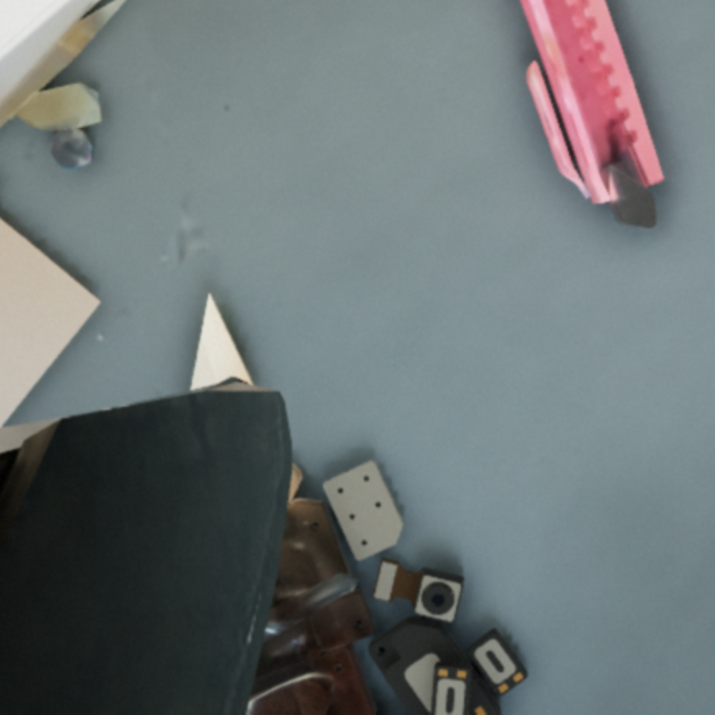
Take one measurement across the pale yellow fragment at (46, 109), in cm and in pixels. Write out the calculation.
Actual size: about 1.8 cm
Endpoints: (14, 113), (99, 103)
Apparent size = sqrt((99 - 14)^2 + (113 - 103)^2) = 86 px
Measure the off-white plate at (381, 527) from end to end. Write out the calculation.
Actual size: about 1.8 cm
Endpoints: (347, 470), (383, 549)
Apparent size = sqrt((383 - 347)^2 + (549 - 470)^2) = 87 px
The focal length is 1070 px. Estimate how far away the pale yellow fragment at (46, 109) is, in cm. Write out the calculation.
Distance = focal length * actual size / apparent size = 1070 * 1.8 / 86 = 22.4 cm
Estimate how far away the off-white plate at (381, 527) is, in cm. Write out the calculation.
Distance = focal length * actual size / apparent size = 1070 * 1.8 / 87 = 22.1 cm
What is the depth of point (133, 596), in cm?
6.4
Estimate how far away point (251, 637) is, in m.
0.092
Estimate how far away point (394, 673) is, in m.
0.222
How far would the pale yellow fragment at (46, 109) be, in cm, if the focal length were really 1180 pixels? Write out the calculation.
Distance = focal length * actual size / apparent size = 1180 * 1.8 / 86 = 24.7 cm
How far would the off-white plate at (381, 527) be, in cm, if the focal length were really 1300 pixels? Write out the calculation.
Distance = focal length * actual size / apparent size = 1300 * 1.8 / 87 = 26.9 cm
